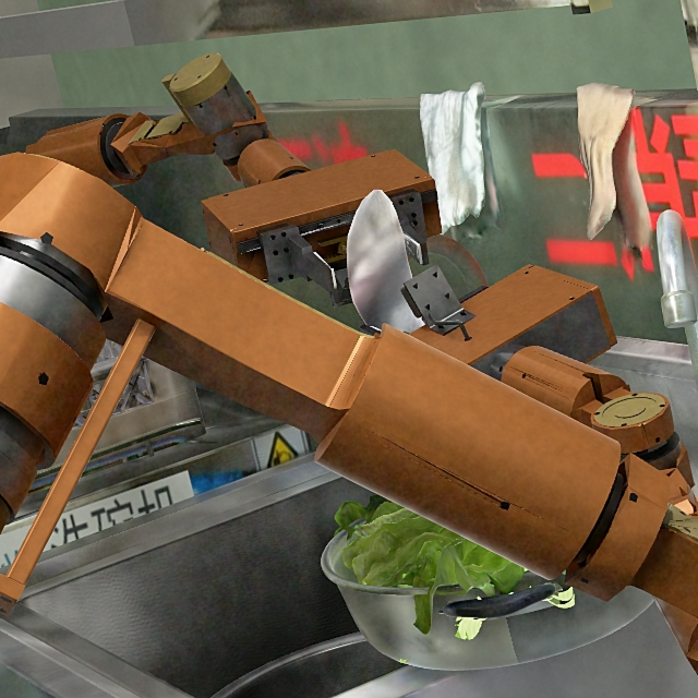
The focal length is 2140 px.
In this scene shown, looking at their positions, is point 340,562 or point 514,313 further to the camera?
point 340,562

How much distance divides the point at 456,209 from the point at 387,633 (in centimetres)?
66.3

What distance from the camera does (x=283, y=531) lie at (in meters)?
2.125

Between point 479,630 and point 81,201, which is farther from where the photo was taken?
point 479,630

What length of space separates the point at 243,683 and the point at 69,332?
123.6 centimetres

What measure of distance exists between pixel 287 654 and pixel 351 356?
1.232m

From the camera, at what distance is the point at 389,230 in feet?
4.763

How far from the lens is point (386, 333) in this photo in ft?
2.929

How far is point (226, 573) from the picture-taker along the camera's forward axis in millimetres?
2099

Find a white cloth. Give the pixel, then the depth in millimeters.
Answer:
(459, 131), 2094 millimeters

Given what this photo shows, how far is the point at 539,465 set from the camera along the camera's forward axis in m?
0.883

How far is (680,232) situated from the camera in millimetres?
1552

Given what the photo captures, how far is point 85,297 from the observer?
870 mm

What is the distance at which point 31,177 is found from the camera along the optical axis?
0.871 metres

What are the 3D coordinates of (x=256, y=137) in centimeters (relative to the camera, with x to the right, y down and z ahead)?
(-7.3, -16.8, 170.3)

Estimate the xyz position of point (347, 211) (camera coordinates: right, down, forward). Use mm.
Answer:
(-1, -99, 1538)

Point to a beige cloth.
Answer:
(609, 122)

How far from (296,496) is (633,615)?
629mm

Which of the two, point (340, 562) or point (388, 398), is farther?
point (340, 562)
